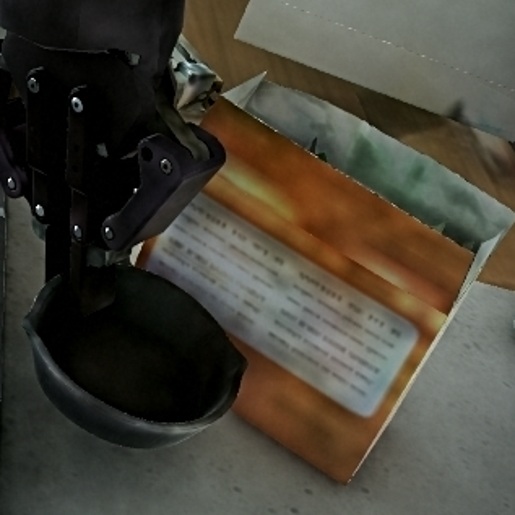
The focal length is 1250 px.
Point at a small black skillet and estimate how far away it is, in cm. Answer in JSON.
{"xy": [163, 345], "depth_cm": 56.1}
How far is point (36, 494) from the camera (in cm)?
50.8
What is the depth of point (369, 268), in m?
0.535
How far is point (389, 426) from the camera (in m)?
0.635
